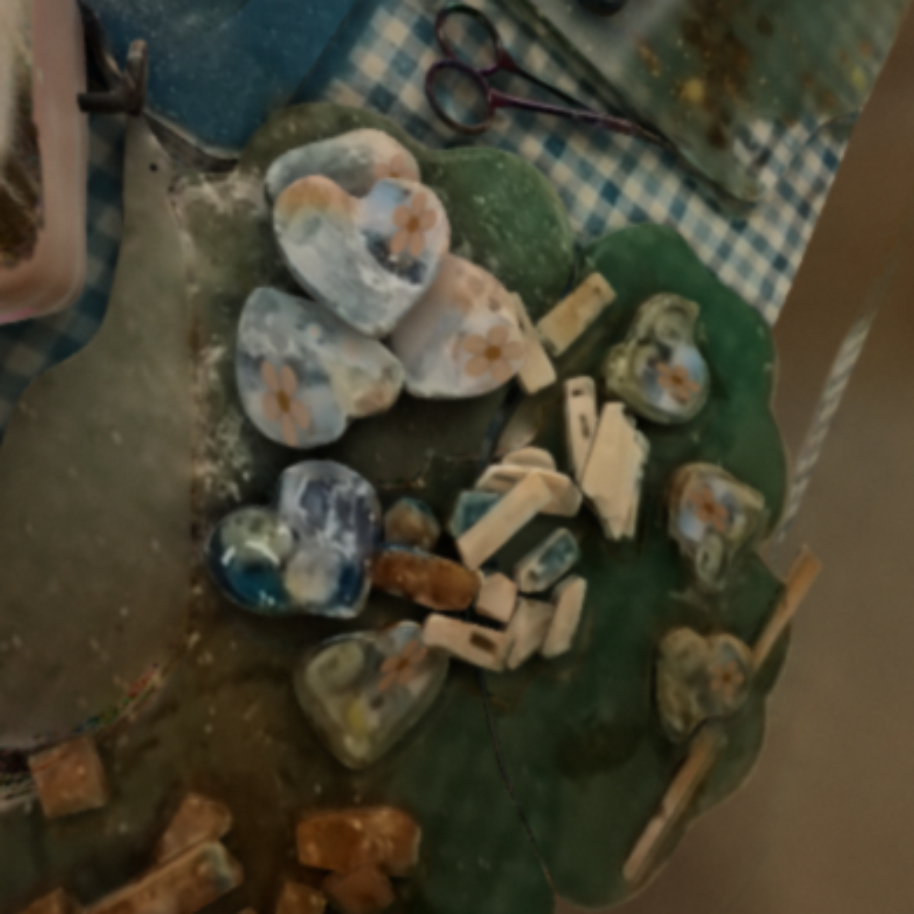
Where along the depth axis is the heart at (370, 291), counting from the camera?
160 mm

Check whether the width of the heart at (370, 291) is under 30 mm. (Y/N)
N

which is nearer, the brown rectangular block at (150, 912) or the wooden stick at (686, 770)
The brown rectangular block

